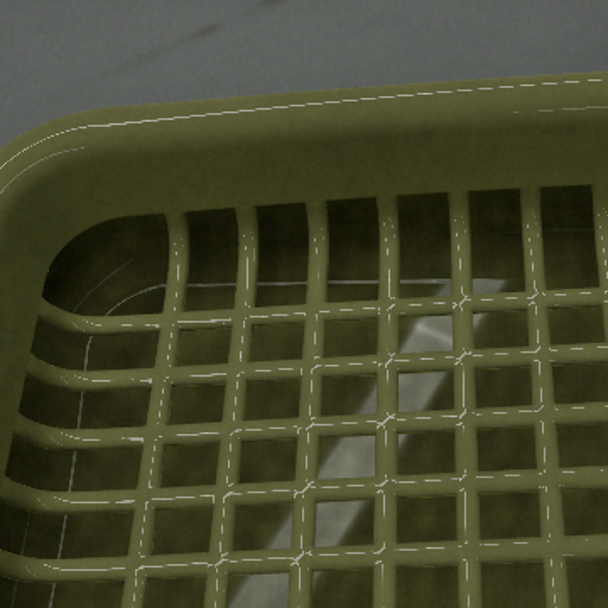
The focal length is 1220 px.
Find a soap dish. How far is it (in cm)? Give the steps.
Position in the image: (14, 193)
Edge pixels: (437, 81), (437, 565)
Apparent size = 565 - 81 = 484 px
Real size ≈ 6.2 cm
Distance = focal length * real size / apparent size = 1220 * 6.2 / 484 = 15.6 cm
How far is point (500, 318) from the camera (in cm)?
17.7
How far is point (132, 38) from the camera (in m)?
0.221
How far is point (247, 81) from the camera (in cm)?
21.2
